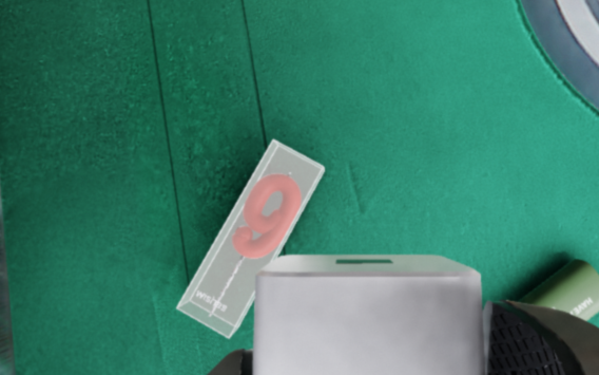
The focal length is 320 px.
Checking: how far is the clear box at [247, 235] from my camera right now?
0.155 m.
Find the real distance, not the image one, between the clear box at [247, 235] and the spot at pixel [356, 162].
0.064 m.
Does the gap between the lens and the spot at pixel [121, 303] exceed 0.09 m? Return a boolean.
True
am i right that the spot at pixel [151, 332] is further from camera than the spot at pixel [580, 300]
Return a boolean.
True
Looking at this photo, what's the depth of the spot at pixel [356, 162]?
0.164 m.
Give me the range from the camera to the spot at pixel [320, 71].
0.170 m.
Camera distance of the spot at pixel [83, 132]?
0.183 m.
